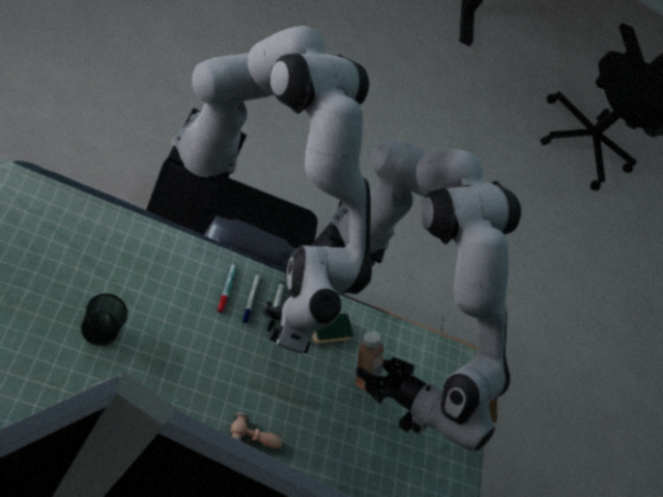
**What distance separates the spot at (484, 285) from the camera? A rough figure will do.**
~5 ft

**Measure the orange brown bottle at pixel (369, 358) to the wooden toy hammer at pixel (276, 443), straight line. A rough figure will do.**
~1 ft

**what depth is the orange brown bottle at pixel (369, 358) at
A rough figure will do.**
~6 ft

